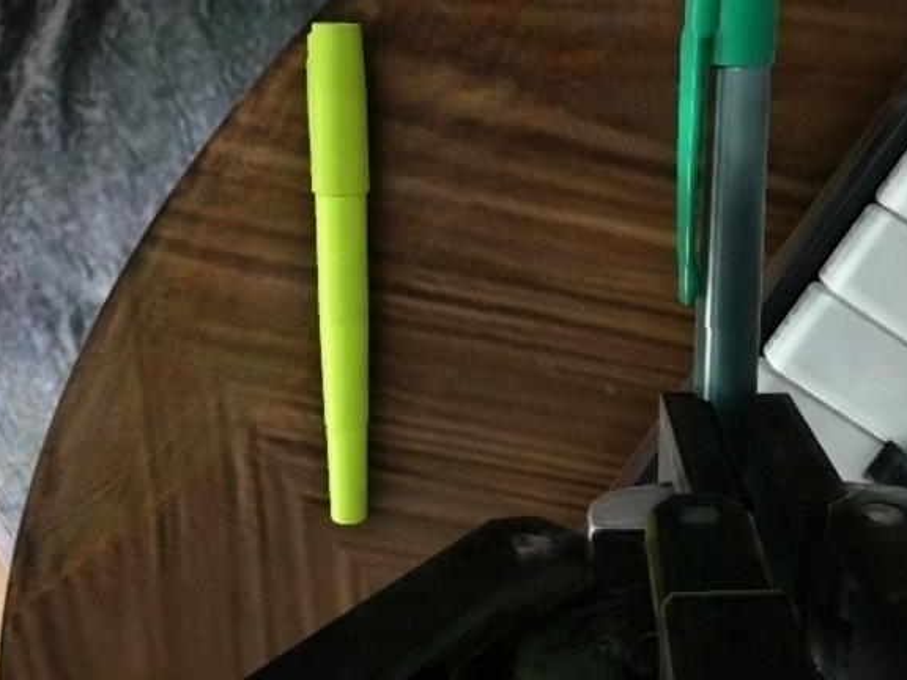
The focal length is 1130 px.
To face the lime highlighter at (333,227) head-on, the hand should translate 2.8 in to the left and 0.6 in up.
The lime highlighter at (333,227) lies ahead of the gripper tips, along the gripper axis, by 3.3 in.
